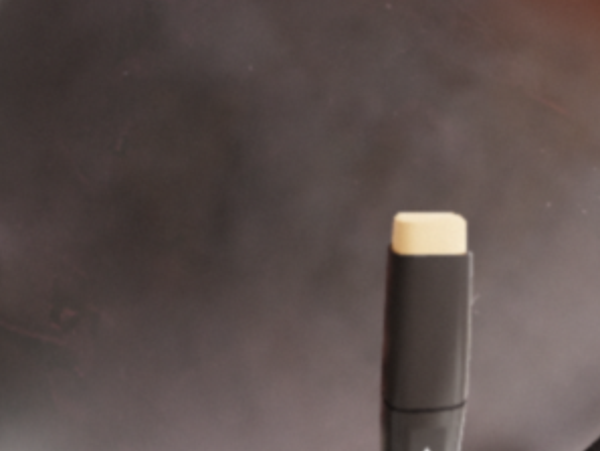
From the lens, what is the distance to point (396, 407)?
0.054 m

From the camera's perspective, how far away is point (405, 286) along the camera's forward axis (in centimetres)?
5.2

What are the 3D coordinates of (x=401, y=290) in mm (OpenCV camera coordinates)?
(14, 9, 53)

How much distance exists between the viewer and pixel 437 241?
0.051 meters

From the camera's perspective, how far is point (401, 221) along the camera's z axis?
2.11 inches

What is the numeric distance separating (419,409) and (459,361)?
10 millimetres

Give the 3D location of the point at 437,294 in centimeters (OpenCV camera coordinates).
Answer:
(1.9, 1.0, 5.1)

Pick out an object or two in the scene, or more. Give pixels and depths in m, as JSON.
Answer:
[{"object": "black marker", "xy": [407, 441], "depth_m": 0.054}]

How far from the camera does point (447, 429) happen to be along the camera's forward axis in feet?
0.174

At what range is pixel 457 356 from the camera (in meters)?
0.052

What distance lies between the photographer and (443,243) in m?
0.051

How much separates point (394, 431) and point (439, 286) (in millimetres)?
26

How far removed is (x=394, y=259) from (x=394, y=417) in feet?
0.084

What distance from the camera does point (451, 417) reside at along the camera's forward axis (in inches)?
2.08
